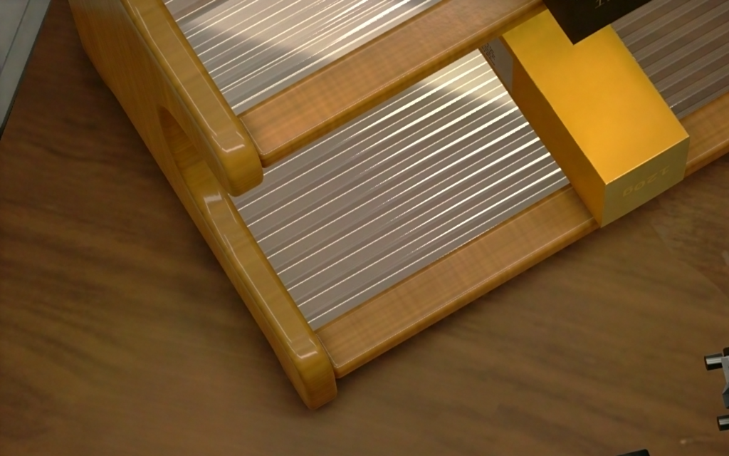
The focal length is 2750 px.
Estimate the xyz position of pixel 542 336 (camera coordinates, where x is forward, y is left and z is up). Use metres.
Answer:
(1.098, -0.071, -0.043)

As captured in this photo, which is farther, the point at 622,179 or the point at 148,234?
the point at 148,234

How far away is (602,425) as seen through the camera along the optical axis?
1083mm

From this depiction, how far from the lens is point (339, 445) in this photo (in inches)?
42.70

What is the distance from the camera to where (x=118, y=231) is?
112.1 cm

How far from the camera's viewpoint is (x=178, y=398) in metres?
1.094

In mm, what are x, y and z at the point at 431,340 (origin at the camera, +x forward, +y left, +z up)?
(1099, -27, -45)

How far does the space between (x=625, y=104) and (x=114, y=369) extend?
23.0cm

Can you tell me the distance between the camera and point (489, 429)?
1084mm

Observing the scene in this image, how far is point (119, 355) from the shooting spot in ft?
3.615

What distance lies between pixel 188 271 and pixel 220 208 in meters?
0.052

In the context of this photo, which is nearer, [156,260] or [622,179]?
[622,179]

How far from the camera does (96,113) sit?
3.744 feet

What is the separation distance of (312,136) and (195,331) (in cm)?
17.1

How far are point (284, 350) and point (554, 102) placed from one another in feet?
0.462

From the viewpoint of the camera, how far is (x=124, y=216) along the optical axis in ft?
3.687

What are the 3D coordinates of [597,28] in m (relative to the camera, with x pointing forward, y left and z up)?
(0.960, -0.081, 0.070)

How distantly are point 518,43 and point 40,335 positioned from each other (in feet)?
0.741

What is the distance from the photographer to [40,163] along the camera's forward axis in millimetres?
1134

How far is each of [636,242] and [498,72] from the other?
3.50 inches
